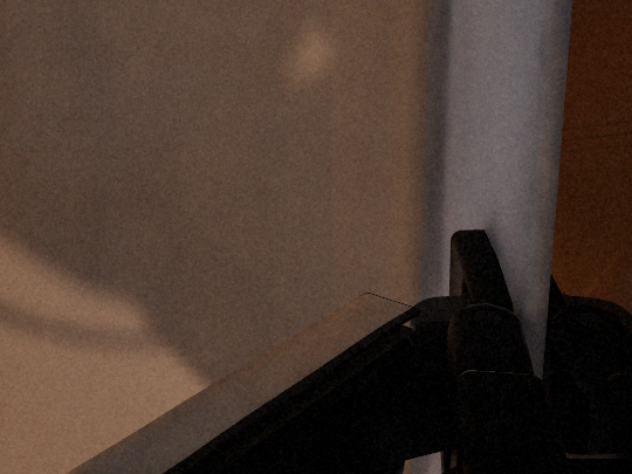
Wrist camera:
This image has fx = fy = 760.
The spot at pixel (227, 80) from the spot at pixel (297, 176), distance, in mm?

42

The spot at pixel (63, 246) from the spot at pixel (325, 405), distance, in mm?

220

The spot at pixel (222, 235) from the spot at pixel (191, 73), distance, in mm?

61

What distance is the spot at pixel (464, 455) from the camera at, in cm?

9

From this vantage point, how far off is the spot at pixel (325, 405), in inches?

4

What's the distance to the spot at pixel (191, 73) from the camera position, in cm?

28

